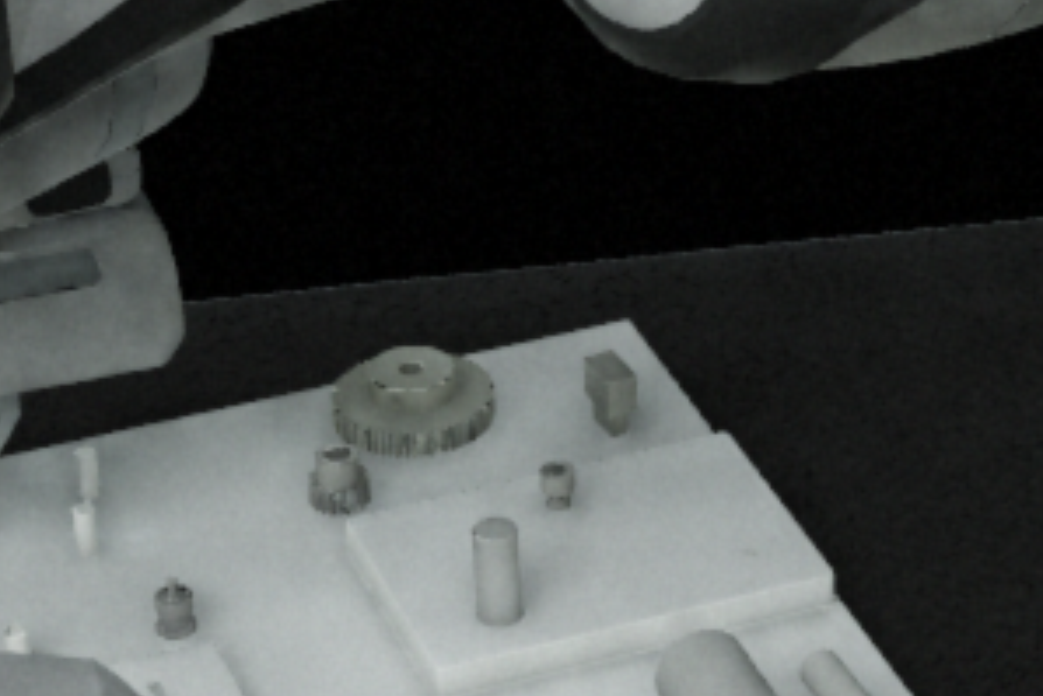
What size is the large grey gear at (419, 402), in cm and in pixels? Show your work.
True size ≈ 6.1 cm
Endpoints: (333, 402), (493, 402)
Size in the image = 493 − 333 = 160 px
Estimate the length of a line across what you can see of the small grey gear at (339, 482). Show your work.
True size ≈ 2.6 cm
Endpoints: (339, 445), (339, 514)
Size in the image = 514 − 445 = 69 px
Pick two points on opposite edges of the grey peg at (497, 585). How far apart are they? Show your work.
True size ≈ 3.9 cm
Endpoints: (497, 517), (497, 626)
Size in the image = 626 − 517 = 109 px
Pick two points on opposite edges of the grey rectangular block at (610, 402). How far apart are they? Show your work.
True size ≈ 3.3 cm
Endpoints: (610, 349), (610, 437)
Size in the image = 437 − 349 = 88 px
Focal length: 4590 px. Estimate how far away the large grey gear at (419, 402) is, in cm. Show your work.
Depth = focal length × true size / size in the image = 4590 × 6.1 / 160 = 175.0 cm
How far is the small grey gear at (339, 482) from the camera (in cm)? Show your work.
Depth = focal length × true size / size in the image = 4590 × 2.6 / 69 = 173.0 cm
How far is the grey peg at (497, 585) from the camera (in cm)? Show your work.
Depth = focal length × true size / size in the image = 4590 × 3.9 / 109 = 164.2 cm
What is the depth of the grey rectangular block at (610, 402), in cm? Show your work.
Depth = focal length × true size / size in the image = 4590 × 3.3 / 88 = 172.1 cm
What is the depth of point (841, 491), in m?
1.73
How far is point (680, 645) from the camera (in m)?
1.57
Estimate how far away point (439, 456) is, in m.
1.74
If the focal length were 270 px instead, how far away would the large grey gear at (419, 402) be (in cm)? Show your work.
Depth = focal length × true size / size in the image = 270 × 6.1 / 160 = 10.3 cm
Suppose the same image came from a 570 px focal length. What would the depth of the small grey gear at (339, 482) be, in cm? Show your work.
Depth = focal length × true size / size in the image = 570 × 2.6 / 69 = 21.5 cm
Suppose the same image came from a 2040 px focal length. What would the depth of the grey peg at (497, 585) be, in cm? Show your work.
Depth = focal length × true size / size in the image = 2040 × 3.9 / 109 = 73.0 cm
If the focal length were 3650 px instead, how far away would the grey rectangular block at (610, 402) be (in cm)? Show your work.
Depth = focal length × true size / size in the image = 3650 × 3.3 / 88 = 136.9 cm
